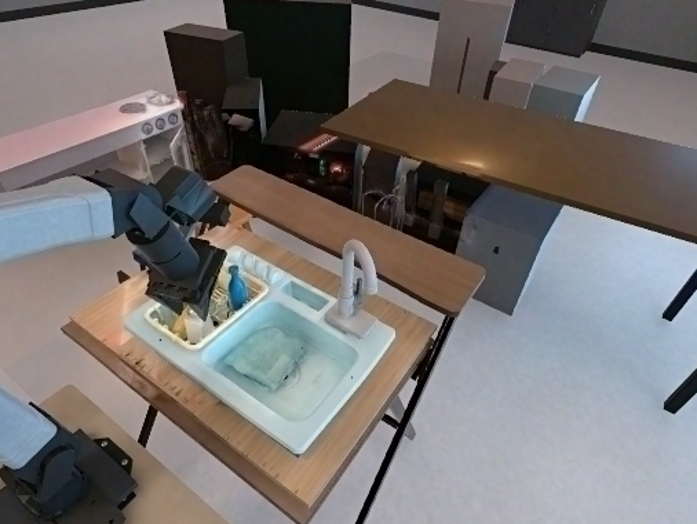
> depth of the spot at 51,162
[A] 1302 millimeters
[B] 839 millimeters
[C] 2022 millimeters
C
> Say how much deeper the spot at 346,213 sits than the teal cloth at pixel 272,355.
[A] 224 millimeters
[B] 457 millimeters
A
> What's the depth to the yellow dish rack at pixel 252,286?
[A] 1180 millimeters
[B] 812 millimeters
B
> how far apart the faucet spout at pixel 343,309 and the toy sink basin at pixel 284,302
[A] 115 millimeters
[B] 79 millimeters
A
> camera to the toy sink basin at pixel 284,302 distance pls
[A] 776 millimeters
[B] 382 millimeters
A
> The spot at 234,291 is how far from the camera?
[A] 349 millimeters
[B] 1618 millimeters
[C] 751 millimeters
C
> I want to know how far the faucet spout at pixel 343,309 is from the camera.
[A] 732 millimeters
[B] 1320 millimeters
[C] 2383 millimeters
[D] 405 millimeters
A
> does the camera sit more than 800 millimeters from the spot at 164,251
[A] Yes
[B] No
B
